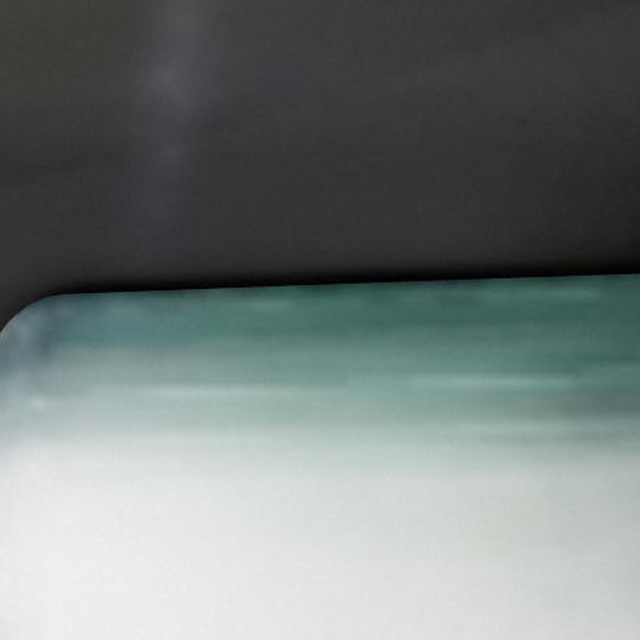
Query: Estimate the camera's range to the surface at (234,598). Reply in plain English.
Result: That's 4.9 in.
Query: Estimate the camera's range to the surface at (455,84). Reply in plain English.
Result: That's 5.4 in.
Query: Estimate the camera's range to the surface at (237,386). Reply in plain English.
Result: That's 4.8 in.
